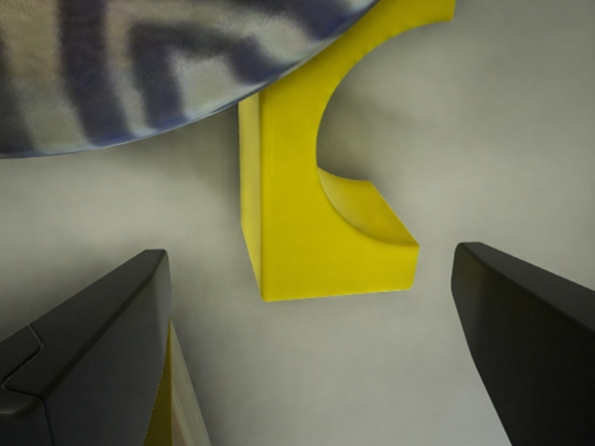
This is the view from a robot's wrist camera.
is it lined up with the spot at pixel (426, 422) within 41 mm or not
Nope
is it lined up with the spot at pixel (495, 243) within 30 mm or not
Nope
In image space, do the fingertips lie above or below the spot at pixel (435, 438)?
Above
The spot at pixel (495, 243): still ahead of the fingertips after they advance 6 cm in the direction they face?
Nope
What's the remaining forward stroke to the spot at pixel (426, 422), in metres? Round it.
0.04
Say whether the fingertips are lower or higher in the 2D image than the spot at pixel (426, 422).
Higher
